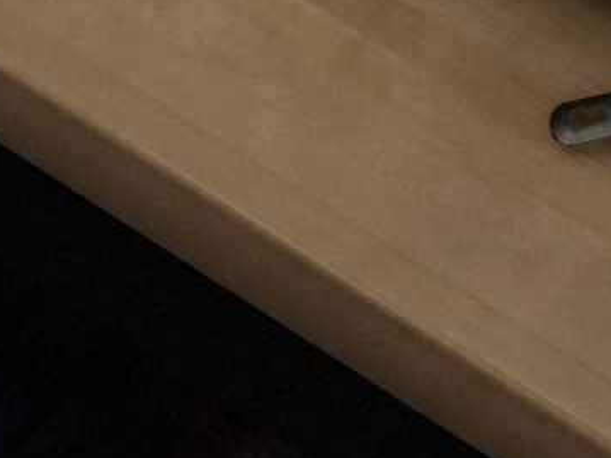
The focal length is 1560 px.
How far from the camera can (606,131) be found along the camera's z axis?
0.542 m

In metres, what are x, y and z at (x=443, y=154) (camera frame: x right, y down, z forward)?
(0.047, -0.026, 0.534)

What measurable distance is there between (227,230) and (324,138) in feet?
0.160

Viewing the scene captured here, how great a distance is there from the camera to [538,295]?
50.2 cm

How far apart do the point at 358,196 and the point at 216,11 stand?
93mm

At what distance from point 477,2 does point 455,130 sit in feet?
0.230

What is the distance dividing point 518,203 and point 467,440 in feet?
0.270

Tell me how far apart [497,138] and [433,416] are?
0.338ft

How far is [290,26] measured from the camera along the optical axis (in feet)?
1.833

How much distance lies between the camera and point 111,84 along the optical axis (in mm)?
523

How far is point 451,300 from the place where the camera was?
1.618ft

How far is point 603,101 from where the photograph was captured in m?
0.550

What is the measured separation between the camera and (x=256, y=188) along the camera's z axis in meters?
0.507

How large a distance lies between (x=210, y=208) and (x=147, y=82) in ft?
0.174

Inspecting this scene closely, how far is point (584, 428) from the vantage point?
0.472 metres

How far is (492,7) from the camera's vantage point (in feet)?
1.929

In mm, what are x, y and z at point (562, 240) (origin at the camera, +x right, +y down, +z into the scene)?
(86, 4, 519)

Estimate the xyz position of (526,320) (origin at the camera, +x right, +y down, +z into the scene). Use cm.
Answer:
(7.0, 2.9, 49.4)
